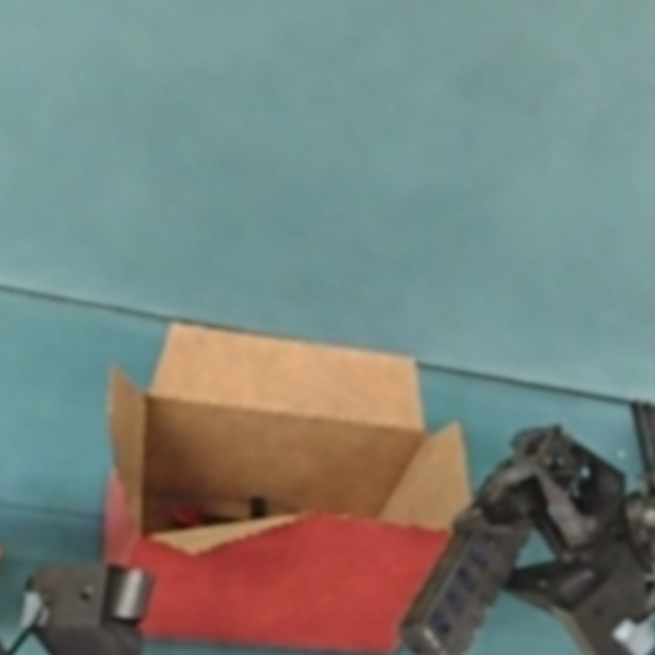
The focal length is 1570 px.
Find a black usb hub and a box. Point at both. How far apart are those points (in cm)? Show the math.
Black usb hub: at (453, 589), depth: about 105.8 cm
Box: at (296, 445), depth: about 130.8 cm
Offset across the image: about 16.9 cm
Depth offset = 130.8 - 105.8 = 25.0 cm
Total distance = sqrt(offset across the image^2 + depth offset^2) = sqrt(16.9^2 + 25.0^2) = 30.2 cm
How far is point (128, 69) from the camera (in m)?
1.257
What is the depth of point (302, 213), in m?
1.402
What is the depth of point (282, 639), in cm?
128.5
